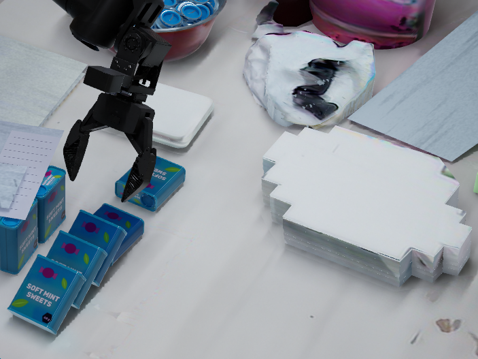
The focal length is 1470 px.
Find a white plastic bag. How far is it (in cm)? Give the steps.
Pixel: (340, 83)
Edges: (243, 73), (373, 85)
Size in pixels = √((373 − 243)² + (85 − 73)²) = 131 px
Actual size ≈ 25.4 cm
Depth = focal length × actual size ÷ size in pixels = 1470 × 25.4 ÷ 131 = 285.0 cm
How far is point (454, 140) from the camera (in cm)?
273.6
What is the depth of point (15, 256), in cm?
237.8
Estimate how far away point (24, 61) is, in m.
2.86
